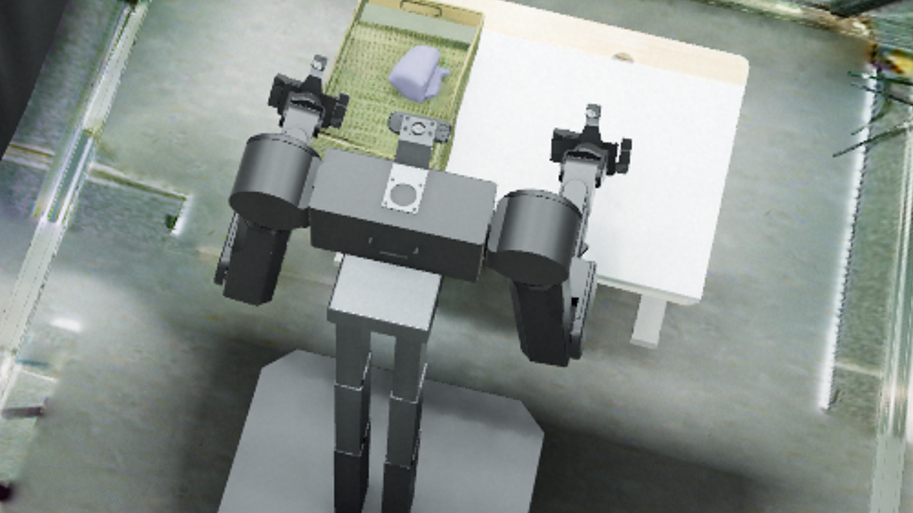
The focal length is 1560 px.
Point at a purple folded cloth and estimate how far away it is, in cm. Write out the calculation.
Position in the image: (408, 73)
Edges: (401, 93), (439, 55)
Size in pixels = sqrt((439 - 401)**2 + (93 - 55)**2) = 54 px
True size ~ 11.3 cm
Depth = focal length * true size / size in pixels = 1560 * 11.3 / 54 = 326.4 cm
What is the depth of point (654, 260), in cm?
298.4
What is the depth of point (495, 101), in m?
3.17
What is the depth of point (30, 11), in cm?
376.6
